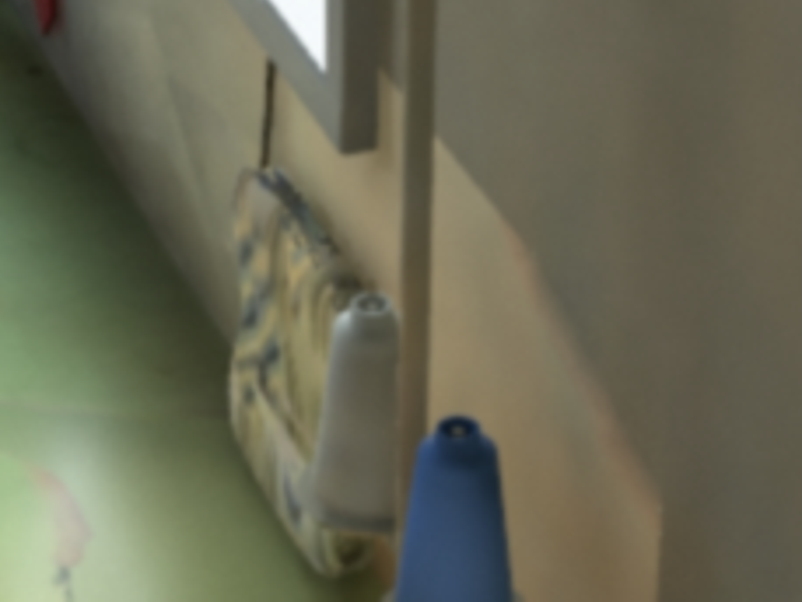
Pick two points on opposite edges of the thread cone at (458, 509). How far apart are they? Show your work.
True size ≈ 4.7 cm
Edge pixels: (409, 509), (504, 509)
Apparent size = 504 - 409 = 95 px
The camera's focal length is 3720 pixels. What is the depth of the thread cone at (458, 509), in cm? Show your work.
Distance = focal length × true size / apparent size = 3720 × 4.7 / 95 = 184.0 cm
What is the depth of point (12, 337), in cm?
246.6
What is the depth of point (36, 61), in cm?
278.0
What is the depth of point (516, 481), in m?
2.025
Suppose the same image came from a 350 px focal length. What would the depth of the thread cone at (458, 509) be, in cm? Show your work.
Distance = focal length × true size / apparent size = 350 × 4.7 / 95 = 17.3 cm
